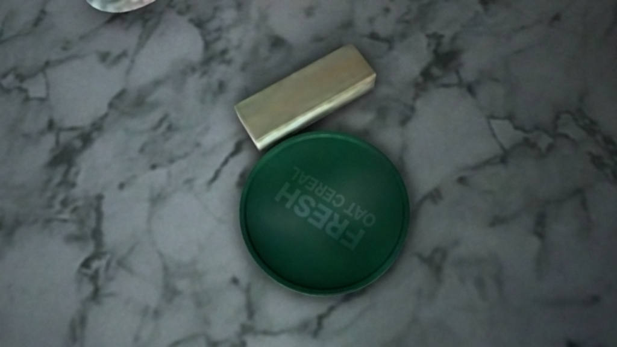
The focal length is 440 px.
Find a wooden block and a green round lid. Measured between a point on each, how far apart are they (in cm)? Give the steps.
Wooden block: pixel (343, 82), depth ≈ 23.4 cm
Green round lid: pixel (328, 246), depth ≈ 21.4 cm
Offset in the image plane ≈ 8.4 cm
Depth offset = 23.4 − 21.4 = 2.0 cm
Distance = √(offset in the image plane² + depth offset²) = √(8.4² + 2.0²) = 8.6 cm
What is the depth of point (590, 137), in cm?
23.2
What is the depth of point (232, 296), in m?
0.214
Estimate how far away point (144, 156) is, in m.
0.243
